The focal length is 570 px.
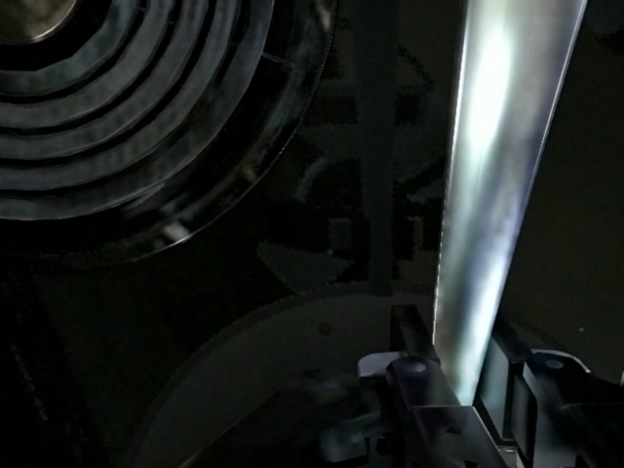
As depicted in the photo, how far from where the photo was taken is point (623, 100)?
0.713 ft

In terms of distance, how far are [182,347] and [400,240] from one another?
10.0 cm

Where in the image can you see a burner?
(167, 68)

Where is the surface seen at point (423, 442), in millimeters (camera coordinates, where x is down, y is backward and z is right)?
(33, -91, 18)

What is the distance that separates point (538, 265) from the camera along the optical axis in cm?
23.1

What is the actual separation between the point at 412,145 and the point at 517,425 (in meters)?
0.120

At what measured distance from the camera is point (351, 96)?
0.218m

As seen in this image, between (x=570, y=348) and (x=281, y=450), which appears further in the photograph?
(x=570, y=348)

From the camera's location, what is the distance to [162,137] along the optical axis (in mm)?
205

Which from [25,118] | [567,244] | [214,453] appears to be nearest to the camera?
[214,453]

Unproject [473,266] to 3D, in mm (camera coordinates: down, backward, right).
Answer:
(8, -133, 38)

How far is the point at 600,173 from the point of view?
22.3 cm

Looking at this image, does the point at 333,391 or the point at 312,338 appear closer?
the point at 333,391

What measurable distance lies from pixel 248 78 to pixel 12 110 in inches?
3.31

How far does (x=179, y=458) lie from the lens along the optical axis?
25.0 centimetres

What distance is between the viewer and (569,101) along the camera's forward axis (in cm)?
21.7

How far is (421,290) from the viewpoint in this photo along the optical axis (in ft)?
0.765
